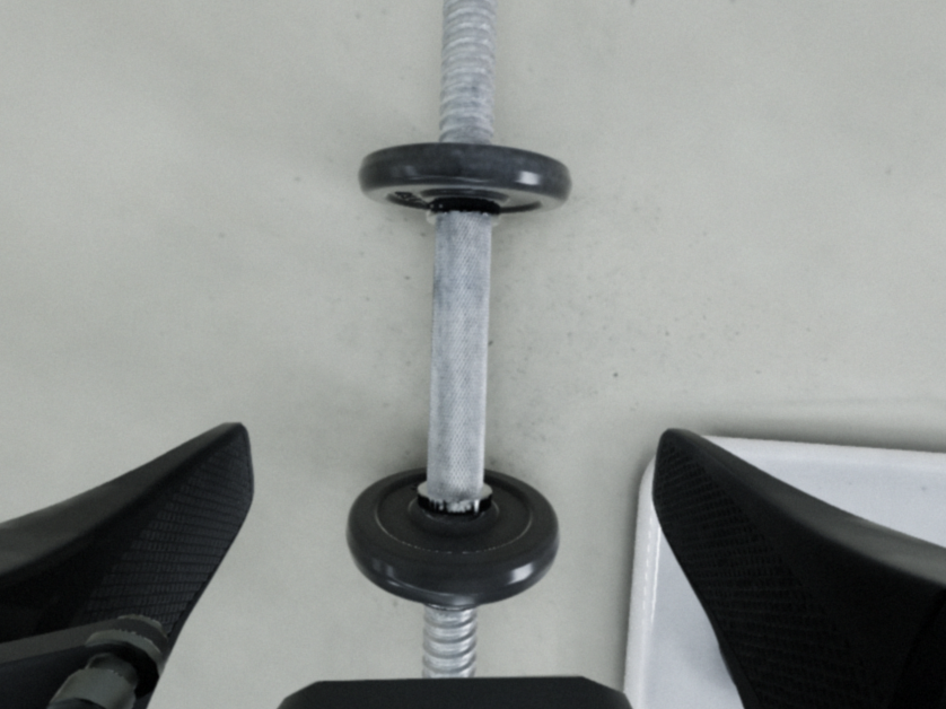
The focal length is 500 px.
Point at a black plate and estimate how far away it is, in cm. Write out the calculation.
Position in the image: (527, 551)
Edges: (345, 533), (559, 541)
Span in the image = √((559 - 345)² + (541 - 533)²) = 214 px
Real span ≈ 8.6 cm
Depth = focal length × real span / span in the image = 500 × 8.6 / 214 = 20.1 cm
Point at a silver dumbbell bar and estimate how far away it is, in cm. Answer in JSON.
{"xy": [454, 364], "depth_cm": 20.9}
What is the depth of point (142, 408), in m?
0.264
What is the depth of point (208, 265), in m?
0.265
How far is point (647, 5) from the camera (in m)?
0.271
